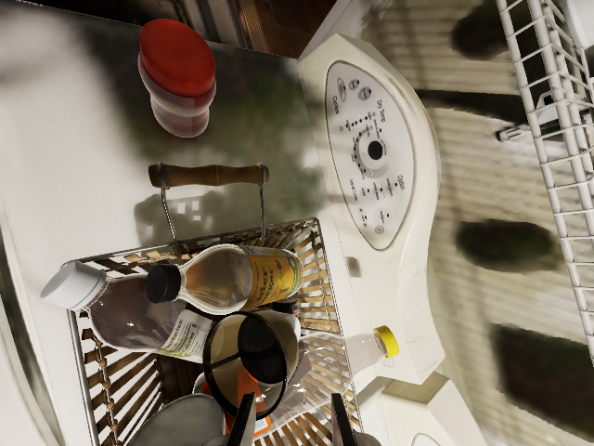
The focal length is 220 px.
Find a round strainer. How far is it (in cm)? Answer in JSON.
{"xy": [253, 329], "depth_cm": 24.7}
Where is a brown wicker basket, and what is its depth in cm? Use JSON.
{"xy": [161, 178], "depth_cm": 18.2}
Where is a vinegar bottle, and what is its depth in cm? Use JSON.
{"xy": [210, 282], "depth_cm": 18.4}
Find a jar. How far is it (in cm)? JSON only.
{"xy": [187, 112], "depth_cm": 24.7}
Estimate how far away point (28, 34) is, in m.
0.244
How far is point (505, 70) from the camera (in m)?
0.433
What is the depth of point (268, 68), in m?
0.403
